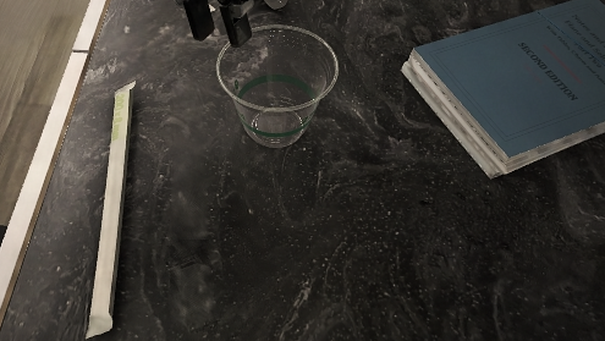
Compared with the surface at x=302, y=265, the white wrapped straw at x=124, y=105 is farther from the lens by 71mm.
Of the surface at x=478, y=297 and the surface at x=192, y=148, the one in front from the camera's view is the surface at x=478, y=297.
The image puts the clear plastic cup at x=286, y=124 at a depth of 477mm.
